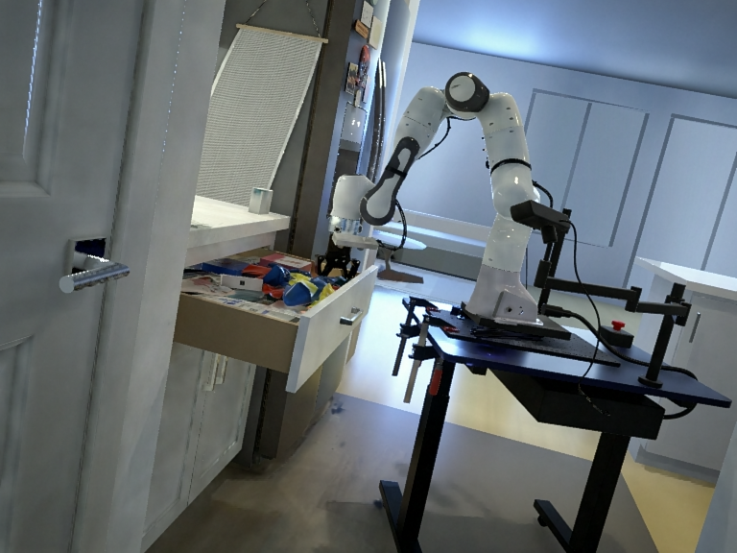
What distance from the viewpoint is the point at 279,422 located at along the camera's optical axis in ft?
6.965

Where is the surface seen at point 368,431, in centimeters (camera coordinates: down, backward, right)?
(68.7, -271.8, 0.2)

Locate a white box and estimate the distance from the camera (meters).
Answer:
[254, 283], 1.495 meters

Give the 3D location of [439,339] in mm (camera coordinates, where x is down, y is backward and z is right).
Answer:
(163, -1586, 185)

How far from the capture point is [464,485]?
2.413m

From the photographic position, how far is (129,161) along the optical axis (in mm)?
887

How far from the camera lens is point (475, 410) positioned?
323.6 centimetres

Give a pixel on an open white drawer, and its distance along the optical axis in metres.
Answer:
(320, 338), 1.316 metres

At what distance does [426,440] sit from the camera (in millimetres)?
1777

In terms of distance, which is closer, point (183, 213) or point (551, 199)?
point (183, 213)

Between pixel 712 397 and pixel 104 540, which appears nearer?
pixel 104 540

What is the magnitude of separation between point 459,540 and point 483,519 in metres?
0.188

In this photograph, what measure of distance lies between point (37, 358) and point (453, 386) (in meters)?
2.936

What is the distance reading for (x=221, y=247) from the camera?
158.4cm

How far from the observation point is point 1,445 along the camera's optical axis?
31.25 inches

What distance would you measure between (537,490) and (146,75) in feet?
7.337

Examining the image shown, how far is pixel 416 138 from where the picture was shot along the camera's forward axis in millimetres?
1709

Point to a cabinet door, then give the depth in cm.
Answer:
[217,409], 179.9 cm

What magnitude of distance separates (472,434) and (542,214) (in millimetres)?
2028

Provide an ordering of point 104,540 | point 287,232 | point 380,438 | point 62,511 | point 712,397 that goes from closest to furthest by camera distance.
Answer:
point 62,511 → point 104,540 → point 712,397 → point 287,232 → point 380,438
